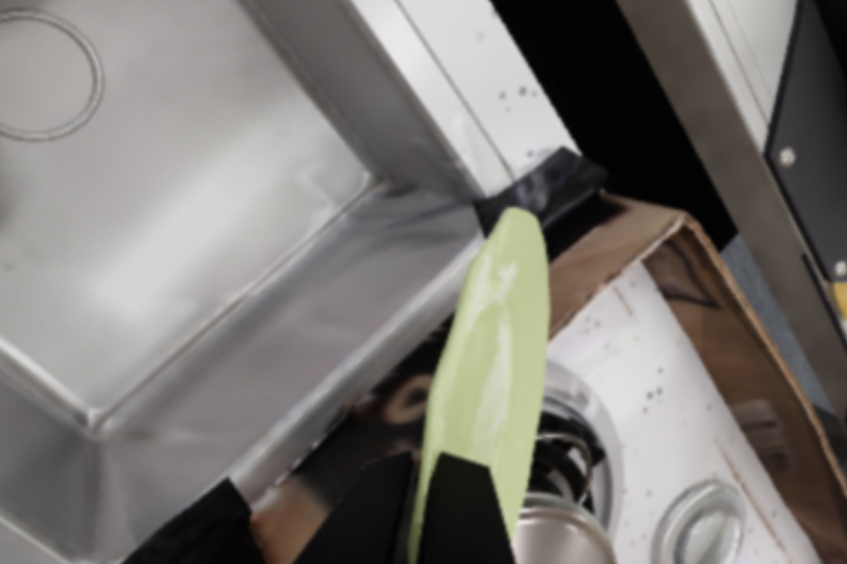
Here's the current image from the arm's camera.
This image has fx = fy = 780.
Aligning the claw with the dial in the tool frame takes 3.9 inches to the right and 4.7 inches down.
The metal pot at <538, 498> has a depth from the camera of 8.8 inches.
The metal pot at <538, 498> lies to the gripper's right.
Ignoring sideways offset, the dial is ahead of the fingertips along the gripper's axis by 6.6 inches.
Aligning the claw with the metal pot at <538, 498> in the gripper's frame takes 1.0 inches to the right and 1.6 inches down.
